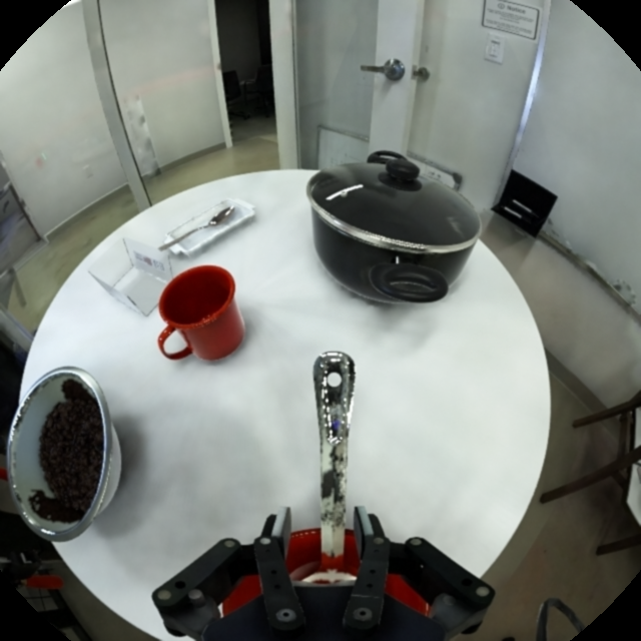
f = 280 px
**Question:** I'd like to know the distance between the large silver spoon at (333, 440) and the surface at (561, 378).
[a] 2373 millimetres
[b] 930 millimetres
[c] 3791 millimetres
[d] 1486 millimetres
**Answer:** [d]

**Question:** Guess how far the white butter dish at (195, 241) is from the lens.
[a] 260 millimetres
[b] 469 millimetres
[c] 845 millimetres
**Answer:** [b]

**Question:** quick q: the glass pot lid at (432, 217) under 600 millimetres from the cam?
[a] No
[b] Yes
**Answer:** [b]

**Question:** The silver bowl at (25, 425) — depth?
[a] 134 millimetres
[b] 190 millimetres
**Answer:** [b]

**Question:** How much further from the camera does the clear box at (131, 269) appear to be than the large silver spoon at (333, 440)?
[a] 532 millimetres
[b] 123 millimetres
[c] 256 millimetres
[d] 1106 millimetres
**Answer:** [c]

